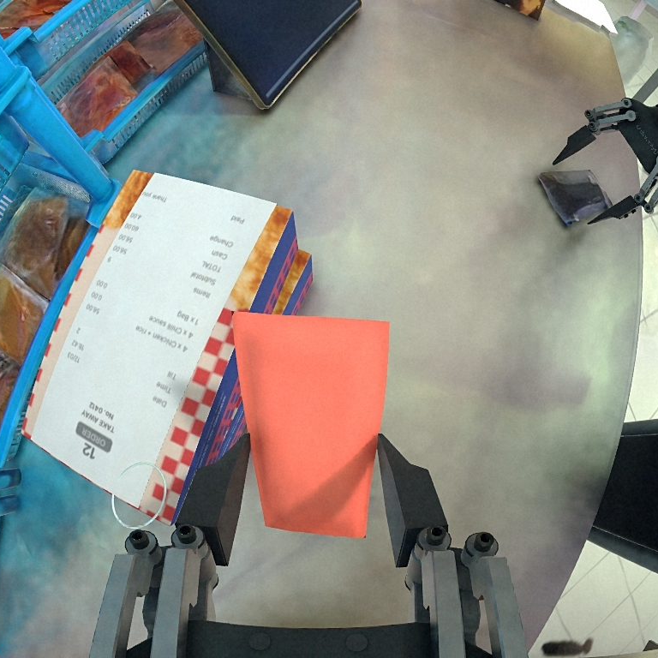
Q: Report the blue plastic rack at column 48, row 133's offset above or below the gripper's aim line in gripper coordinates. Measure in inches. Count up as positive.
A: 6.0
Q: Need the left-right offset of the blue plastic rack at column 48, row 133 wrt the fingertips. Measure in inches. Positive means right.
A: -6.6
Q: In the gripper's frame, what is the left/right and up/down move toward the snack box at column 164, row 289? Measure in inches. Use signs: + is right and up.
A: [-3.1, 2.0]
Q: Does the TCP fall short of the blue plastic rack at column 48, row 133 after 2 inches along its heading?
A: yes
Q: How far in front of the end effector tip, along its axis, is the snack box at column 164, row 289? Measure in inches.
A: 2.1
